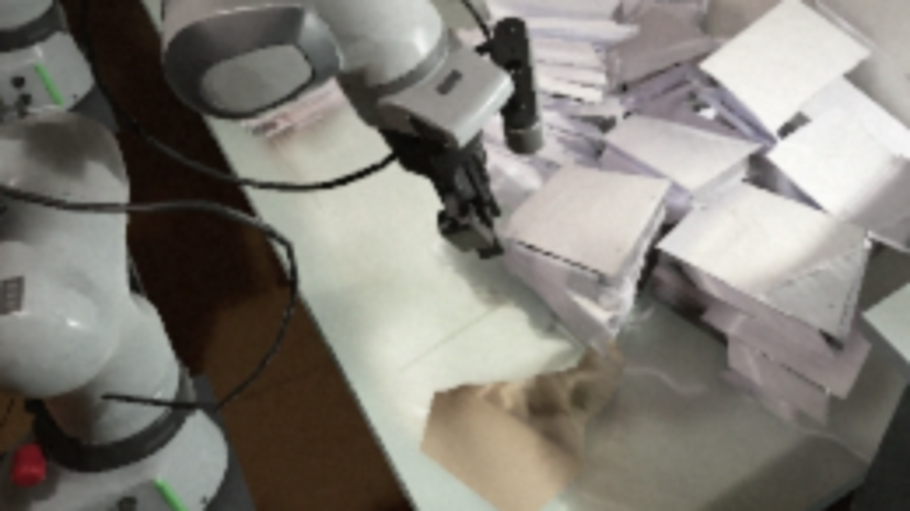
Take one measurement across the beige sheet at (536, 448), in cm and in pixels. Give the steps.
Physical size ≈ 13.3 cm
Edge pixels: (516, 381), (552, 497)
Size in the image = √((552 - 516)² + (497 - 381)²) = 121 px
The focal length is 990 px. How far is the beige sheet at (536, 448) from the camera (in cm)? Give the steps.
Depth = focal length · physical size / size in the image = 990 · 13.3 / 121 = 108.8 cm
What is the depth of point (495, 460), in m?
1.005
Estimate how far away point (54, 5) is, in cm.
135.6
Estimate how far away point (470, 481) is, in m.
0.991
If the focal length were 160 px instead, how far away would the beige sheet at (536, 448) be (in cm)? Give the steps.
Depth = focal length · physical size / size in the image = 160 · 13.3 / 121 = 17.6 cm
